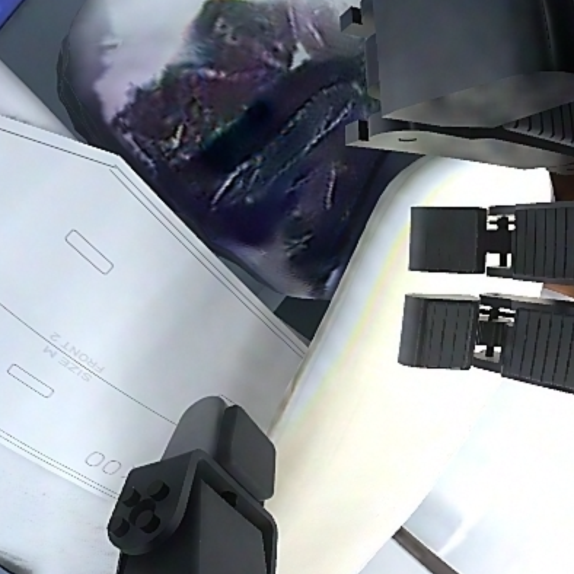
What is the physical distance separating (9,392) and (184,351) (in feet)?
0.509

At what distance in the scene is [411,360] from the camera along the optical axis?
0.129 meters

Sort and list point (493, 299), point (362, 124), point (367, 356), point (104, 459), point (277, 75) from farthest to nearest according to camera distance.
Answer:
1. point (104, 459)
2. point (277, 75)
3. point (367, 356)
4. point (493, 299)
5. point (362, 124)

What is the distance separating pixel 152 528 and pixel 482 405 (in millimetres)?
423

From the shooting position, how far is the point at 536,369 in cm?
10.7

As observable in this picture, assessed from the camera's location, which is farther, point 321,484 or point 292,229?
point 292,229

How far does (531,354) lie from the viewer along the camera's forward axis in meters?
0.109

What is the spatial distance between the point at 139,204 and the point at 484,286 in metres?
0.282

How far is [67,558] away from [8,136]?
1.490ft

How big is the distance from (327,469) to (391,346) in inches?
3.97

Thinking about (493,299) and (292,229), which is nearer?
(493,299)

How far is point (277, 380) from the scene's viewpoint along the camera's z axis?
426 mm

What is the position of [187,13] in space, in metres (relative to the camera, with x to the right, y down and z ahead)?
(-0.085, -0.238, 0.300)

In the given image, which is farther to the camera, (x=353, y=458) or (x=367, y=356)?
(x=353, y=458)

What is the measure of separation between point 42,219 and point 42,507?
11.62 inches

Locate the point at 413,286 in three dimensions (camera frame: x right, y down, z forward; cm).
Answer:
(8.4, 0.1, 26.9)

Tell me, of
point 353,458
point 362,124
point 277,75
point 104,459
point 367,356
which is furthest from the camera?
point 104,459

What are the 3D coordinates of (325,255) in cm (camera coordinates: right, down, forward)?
(3.9, -3.1, 41.9)

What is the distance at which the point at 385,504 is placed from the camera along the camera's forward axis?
14.26 inches

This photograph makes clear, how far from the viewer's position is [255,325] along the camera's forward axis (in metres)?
0.384

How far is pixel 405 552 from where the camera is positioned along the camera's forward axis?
0.637m

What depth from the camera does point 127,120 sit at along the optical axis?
0.986 feet

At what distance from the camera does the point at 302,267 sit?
0.422 meters
